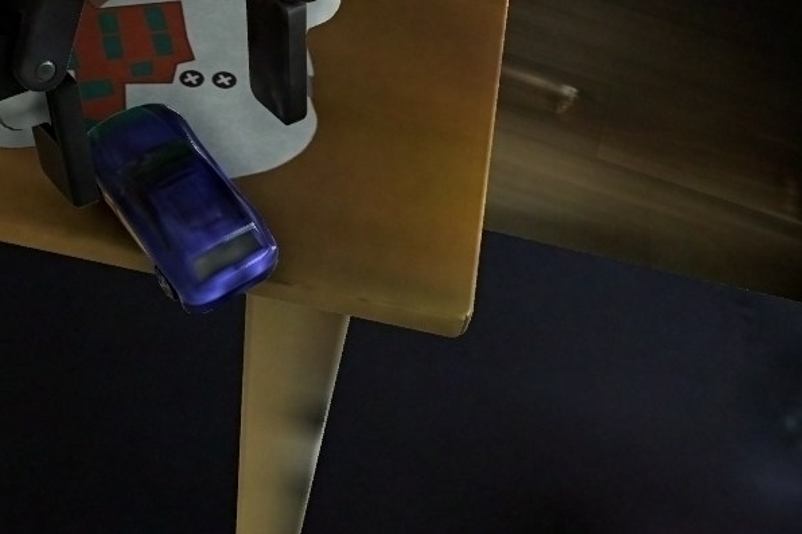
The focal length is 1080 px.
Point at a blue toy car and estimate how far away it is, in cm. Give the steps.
Position in the image: (232, 253)
Edges: (132, 235), (224, 172)
Size in the image = sqrt((224 - 132)^2 + (235 - 172)^2) = 112 px
Actual size: about 3.1 cm
Distance from the camera = focal length * actual size / size in the image = 1080 * 3.1 / 112 = 29.9 cm
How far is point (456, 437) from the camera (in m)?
0.892
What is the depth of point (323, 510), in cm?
83.8
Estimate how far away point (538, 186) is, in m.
1.673
